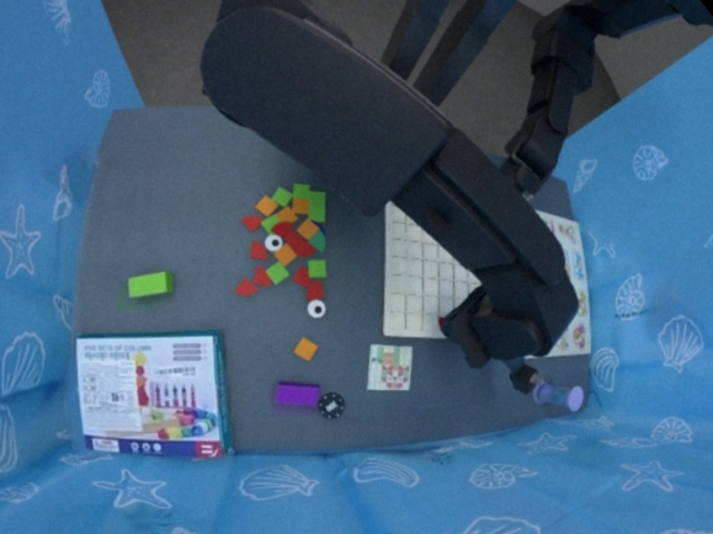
For the log: distance between the purple block at 303,391 and the game box at 121,386, in centimetres? Answer: 26.0 centimeters.
Taking depth into account, what's the distance between the green rectangular block at 139,283 and the spot at pixel 379,366, in centimetres? Answer: 36.6 centimeters.
Quick one: the spot at pixel 563,267 nearer the lens than the purple block at 303,391? Answer yes or no. Answer: Yes.
How far from the camera would you say the purple sand timer at 554,395 is, in centimetres? Answer: 49.0 centimeters.
Looking at this photo, what's the depth of the pattern card at 381,377, in centimetres? Answer: 47.1 centimeters.
Looking at this photo, what's the depth of the puzzle board at 574,350, in centimetres? Answer: 58.3 centimeters.
What depth would a depth sensor at the camera report for the green rectangular block at 139,283, in centimetres? Answer: 38.7 centimeters.
Is it the spot at pixel 368,35 or the game box at 121,386 that's closer to the camera? Answer: The game box at 121,386.
